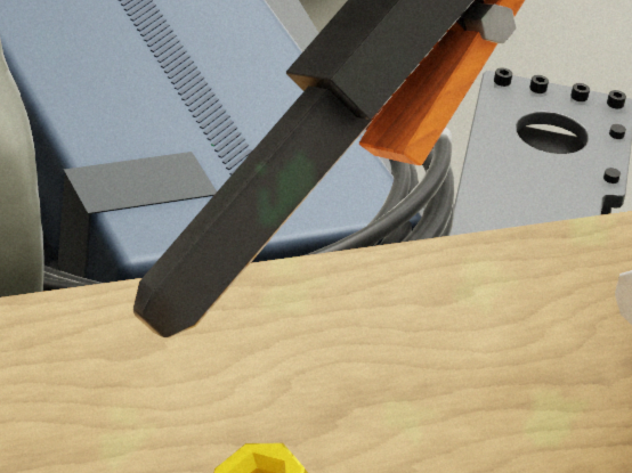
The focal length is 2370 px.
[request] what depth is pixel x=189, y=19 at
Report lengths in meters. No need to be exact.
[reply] 0.84 m
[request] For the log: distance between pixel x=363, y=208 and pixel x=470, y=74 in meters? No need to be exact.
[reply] 0.44 m
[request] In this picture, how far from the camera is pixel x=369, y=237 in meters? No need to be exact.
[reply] 0.73 m
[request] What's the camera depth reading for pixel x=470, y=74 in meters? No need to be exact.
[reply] 0.33 m
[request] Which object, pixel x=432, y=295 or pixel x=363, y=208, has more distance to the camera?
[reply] pixel x=363, y=208
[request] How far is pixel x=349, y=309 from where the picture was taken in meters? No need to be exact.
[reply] 0.45 m
